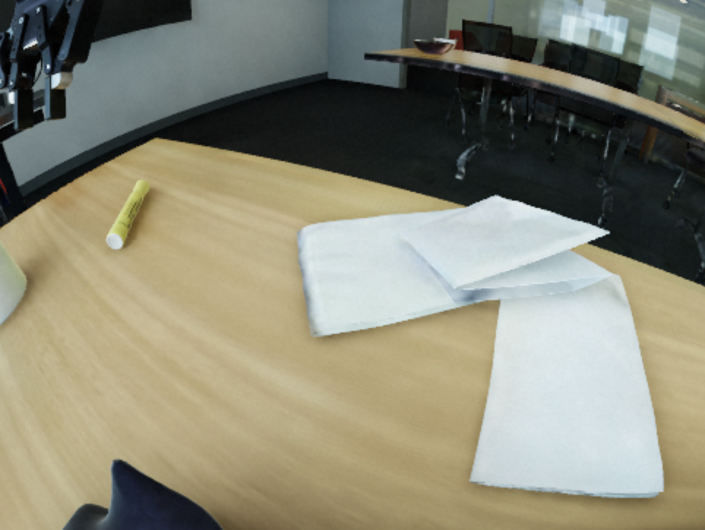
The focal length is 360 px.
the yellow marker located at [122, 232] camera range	0.291 meters
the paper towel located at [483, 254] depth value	0.230 meters
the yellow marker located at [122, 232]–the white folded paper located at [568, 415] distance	0.381 meters
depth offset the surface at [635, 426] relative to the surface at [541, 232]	-0.084 meters
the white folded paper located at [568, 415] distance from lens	0.161 meters
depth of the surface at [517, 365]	0.194 meters
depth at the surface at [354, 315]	0.225 meters
